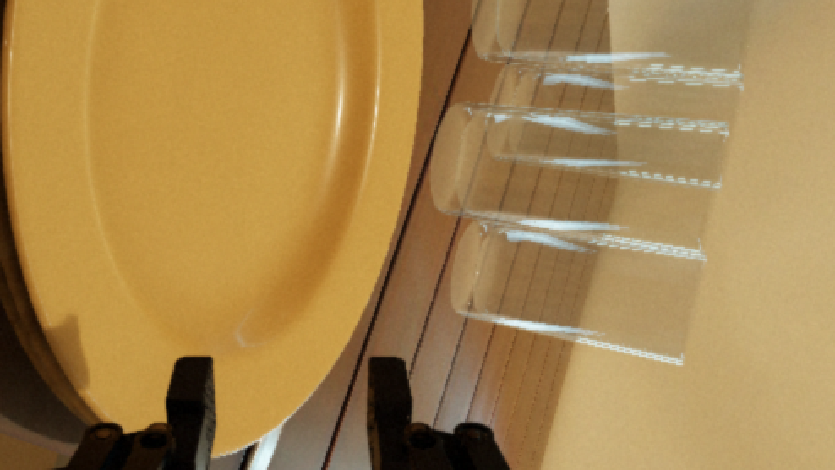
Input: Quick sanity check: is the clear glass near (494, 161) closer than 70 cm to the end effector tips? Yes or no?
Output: yes
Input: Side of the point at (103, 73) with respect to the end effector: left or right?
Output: left
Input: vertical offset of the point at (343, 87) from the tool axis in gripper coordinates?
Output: up 3 cm
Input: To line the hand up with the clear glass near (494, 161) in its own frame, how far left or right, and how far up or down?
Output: right 11 cm, then down 3 cm
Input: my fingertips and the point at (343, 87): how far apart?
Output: 18 cm
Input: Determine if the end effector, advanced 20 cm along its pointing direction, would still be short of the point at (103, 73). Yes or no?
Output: no
